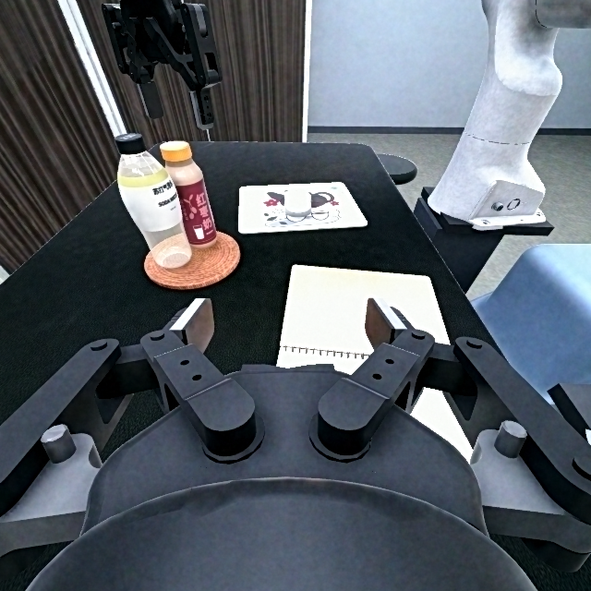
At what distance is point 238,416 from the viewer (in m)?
0.059

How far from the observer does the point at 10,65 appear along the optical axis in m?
0.720

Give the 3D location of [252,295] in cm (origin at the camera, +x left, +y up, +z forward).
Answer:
(6.5, -0.1, 40.8)

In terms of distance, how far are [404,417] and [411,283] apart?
1.235 feet

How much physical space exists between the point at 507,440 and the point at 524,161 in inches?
23.97

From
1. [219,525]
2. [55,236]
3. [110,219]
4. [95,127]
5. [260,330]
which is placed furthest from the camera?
[95,127]

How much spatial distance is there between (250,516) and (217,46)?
166.1 cm

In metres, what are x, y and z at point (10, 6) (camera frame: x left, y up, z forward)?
(0.714, 0.726, 0.677)

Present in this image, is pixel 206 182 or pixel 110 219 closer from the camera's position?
pixel 110 219

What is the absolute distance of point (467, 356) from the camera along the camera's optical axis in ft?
0.303

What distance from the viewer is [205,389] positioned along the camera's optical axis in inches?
2.76

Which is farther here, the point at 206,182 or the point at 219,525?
the point at 206,182

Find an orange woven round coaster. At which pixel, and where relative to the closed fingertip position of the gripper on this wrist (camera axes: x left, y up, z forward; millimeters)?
(224, 249), offset (121, 88, 317)

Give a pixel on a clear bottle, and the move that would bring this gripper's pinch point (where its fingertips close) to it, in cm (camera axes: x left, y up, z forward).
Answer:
(165, 231), offset (17.9, 9.8, 22.4)

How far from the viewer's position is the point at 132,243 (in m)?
0.500

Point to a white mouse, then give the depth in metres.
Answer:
[296, 206], 0.548 metres

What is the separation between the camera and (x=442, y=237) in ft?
1.856

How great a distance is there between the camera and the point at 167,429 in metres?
0.066

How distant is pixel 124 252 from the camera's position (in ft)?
1.574

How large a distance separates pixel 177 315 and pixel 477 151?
57.7cm
